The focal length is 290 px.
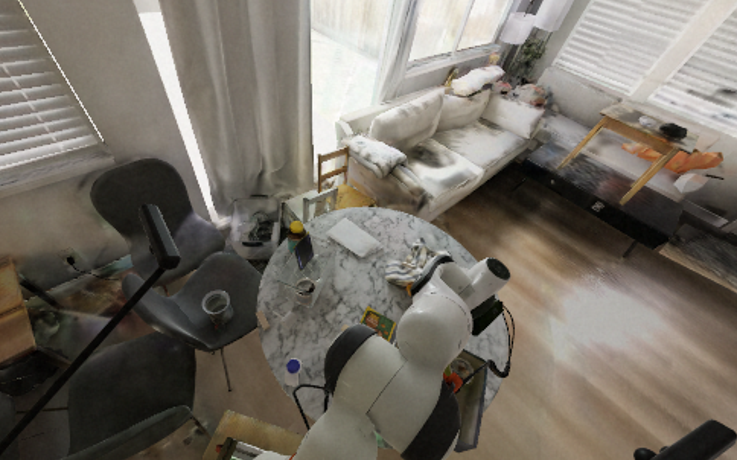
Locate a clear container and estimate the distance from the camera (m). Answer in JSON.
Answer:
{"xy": [315, 267], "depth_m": 1.246}

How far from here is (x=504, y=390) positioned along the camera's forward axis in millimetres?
1803

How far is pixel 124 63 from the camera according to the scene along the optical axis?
3.934 ft

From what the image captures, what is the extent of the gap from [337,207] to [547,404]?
1851mm

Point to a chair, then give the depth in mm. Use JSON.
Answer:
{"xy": [151, 380], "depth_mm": 1097}

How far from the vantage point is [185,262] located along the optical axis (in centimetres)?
145.5

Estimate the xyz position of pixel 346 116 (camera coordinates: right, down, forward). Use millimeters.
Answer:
(-208, -916, 2343)

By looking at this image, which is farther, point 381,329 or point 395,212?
point 395,212

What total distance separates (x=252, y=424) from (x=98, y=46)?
1.581 metres

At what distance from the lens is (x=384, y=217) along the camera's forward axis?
1530 millimetres

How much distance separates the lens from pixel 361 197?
2361mm

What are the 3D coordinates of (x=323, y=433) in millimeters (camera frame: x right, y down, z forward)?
(-64, 271, 372)

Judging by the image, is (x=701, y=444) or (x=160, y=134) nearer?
(x=701, y=444)

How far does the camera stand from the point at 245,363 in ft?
5.255

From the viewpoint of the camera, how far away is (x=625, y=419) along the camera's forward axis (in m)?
1.837

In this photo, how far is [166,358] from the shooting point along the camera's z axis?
1.147 m

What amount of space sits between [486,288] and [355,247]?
0.714 metres

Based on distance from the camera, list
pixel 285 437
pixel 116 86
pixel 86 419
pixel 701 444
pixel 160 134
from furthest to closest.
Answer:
pixel 160 134 → pixel 116 86 → pixel 86 419 → pixel 285 437 → pixel 701 444

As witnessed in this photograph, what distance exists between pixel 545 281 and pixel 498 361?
1606 millimetres
